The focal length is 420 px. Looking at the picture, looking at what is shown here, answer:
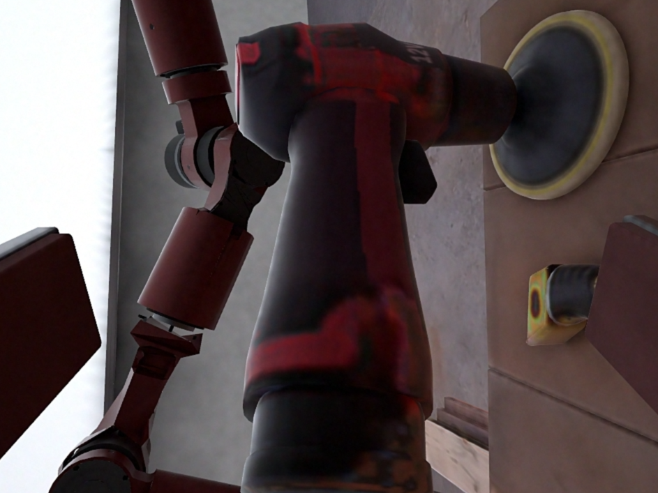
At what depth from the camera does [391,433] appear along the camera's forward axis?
0.092m

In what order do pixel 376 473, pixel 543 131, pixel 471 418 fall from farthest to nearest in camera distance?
1. pixel 471 418
2. pixel 543 131
3. pixel 376 473

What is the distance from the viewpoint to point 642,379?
0.063m

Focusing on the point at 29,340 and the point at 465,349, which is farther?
the point at 465,349

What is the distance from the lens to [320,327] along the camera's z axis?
0.102m

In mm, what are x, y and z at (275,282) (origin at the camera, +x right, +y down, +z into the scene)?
(-15, 10, 119)

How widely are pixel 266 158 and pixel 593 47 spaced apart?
0.292 metres

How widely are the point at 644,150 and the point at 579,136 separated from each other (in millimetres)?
29

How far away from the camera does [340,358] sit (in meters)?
0.097

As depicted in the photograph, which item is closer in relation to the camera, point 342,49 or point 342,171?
point 342,171

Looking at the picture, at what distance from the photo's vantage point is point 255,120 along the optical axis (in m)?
0.179

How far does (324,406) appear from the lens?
9.2 centimetres

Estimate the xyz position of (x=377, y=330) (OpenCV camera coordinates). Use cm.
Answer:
(1.2, 2.1, 10.4)

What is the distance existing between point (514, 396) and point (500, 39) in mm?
233

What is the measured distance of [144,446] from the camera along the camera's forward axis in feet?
1.209

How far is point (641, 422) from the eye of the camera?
0.182m

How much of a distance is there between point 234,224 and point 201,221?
3.7 centimetres

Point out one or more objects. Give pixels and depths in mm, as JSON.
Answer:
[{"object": "reddish-brown plank", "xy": [479, 413], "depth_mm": 633}]
